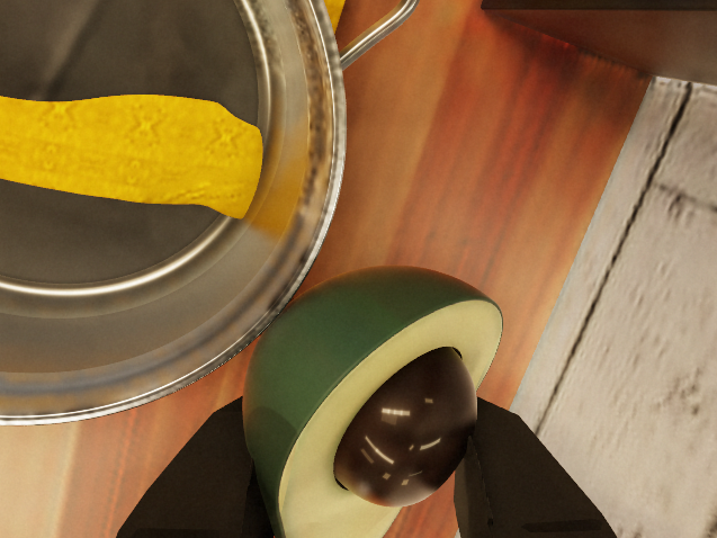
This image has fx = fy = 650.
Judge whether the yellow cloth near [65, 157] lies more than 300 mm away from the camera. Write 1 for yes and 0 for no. 0
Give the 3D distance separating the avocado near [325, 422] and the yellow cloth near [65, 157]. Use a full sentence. The straight-line distance between the avocado near [325, 422] and the yellow cloth near [65, 157] is 70 mm.
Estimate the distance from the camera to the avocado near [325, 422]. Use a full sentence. The avocado near [325, 422] appears at a camera distance of 97 mm.
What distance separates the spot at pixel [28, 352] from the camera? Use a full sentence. The camera sees the spot at pixel [28, 352] at a depth of 117 mm.
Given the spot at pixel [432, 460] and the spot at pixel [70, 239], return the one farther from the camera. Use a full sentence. Between the spot at pixel [432, 460] and the spot at pixel [70, 239], the one lying at greater depth is the spot at pixel [70, 239].
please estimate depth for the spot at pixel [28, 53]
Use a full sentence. The spot at pixel [28, 53] lies at roughly 114 mm from the camera.
